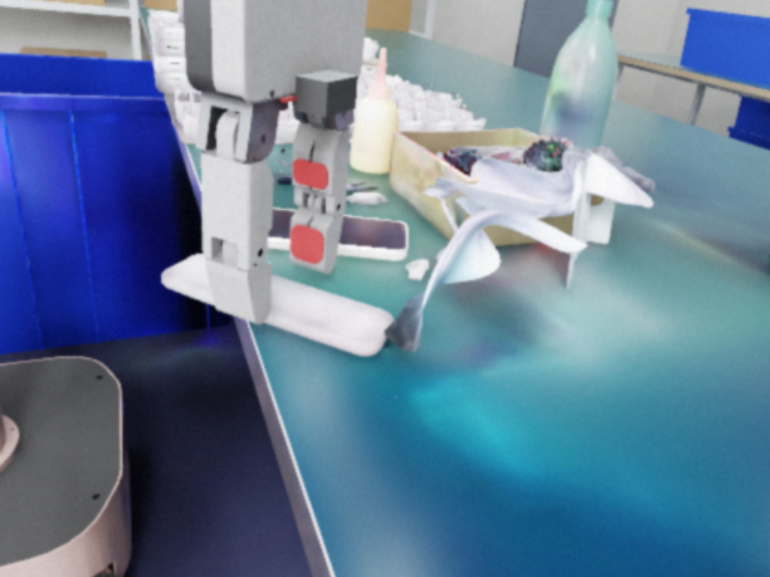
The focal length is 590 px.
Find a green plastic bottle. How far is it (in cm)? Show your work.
Position in the image: (581, 111)
Opposite edges: (552, 73), (614, 87)
Span in the image = sqrt((614 - 552)^2 + (87 - 73)^2) = 64 px
True span ≈ 8.2 cm
Depth = focal length * true span / span in the image = 590 * 8.2 / 64 = 75.6 cm
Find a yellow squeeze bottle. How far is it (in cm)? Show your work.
Position in the image: (381, 124)
Opposite edges: (368, 172), (380, 100)
Span in the image = sqrt((380 - 368)^2 + (172 - 100)^2) = 73 px
True span ≈ 9.8 cm
Depth = focal length * true span / span in the image = 590 * 9.8 / 73 = 79.2 cm
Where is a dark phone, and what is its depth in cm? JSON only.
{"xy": [367, 230], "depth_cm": 60.5}
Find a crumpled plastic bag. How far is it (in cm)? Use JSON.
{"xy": [500, 199], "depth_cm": 52.0}
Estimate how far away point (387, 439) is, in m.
0.354
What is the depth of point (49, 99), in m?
1.342
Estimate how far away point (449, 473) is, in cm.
33.5
